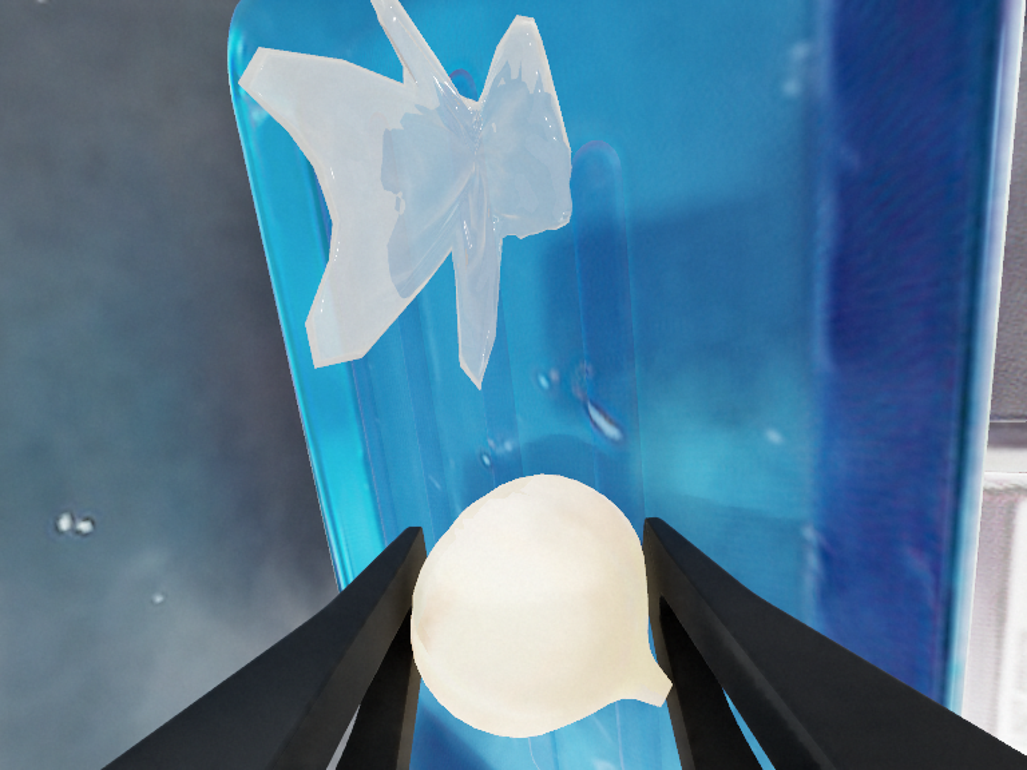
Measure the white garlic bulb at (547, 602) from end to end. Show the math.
Physical span ≈ 4.0 cm
Endpoints: (410, 632), (645, 581)
Span in the image = √((645 − 410)² + (632 − 581)²) = 240 px
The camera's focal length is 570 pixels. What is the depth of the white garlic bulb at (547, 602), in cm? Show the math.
Distance from the camera = focal length × physical span ÷ span in the image = 570 × 4.0 ÷ 240 = 9.5 cm
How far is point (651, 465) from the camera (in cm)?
13.0
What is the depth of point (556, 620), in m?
0.09
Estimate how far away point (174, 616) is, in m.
0.27
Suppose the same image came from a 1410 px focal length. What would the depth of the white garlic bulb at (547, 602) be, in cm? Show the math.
Distance from the camera = focal length × physical span ÷ span in the image = 1410 × 4.0 ÷ 240 = 23.5 cm
